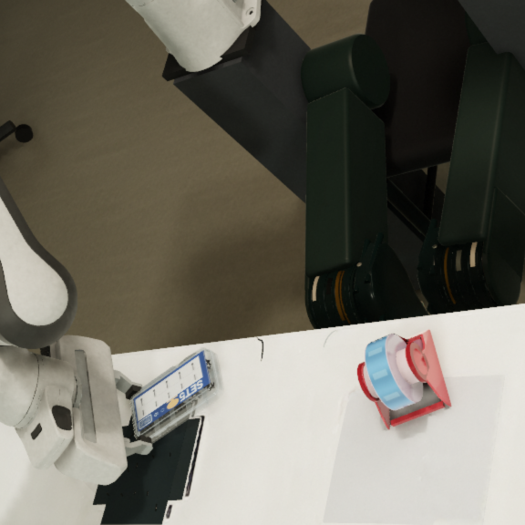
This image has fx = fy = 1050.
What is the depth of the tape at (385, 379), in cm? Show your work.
True size ≈ 9.3 cm
Opposite edges: (386, 335), (417, 417)
Apparent size = √((417 - 386)² + (417 - 335)²) = 88 px
Depth = focal length × true size / apparent size = 1050 × 9.3 / 88 = 111.0 cm
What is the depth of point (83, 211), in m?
3.006
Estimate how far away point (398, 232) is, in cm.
195.1
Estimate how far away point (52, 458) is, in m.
1.172
